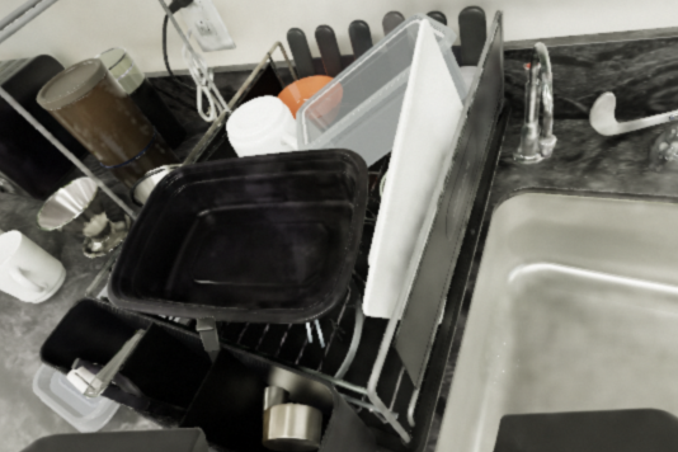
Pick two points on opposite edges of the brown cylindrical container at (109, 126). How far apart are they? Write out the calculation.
True size: about 9.7 cm
Endpoints: (84, 147), (136, 105)
Apparent size = sqrt((136 - 84)^2 + (147 - 105)^2) = 67 px
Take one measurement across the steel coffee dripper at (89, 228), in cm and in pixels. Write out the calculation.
True size: about 12.9 cm
Endpoints: (54, 192), (112, 251)
Apparent size = sqrt((112 - 54)^2 + (251 - 192)^2) = 83 px
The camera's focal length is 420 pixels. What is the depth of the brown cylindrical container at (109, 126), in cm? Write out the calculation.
Depth = focal length * true size / apparent size = 420 * 9.7 / 67 = 60.8 cm
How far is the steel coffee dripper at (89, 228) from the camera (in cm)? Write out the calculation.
Depth = focal length * true size / apparent size = 420 * 12.9 / 83 = 65.3 cm
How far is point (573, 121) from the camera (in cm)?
51.5
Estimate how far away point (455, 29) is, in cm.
49.8
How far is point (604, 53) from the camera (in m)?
0.441
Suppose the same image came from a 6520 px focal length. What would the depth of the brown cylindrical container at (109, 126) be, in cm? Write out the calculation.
Depth = focal length * true size / apparent size = 6520 * 9.7 / 67 = 943.9 cm
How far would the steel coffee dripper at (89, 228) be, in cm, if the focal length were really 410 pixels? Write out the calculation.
Depth = focal length * true size / apparent size = 410 * 12.9 / 83 = 63.7 cm
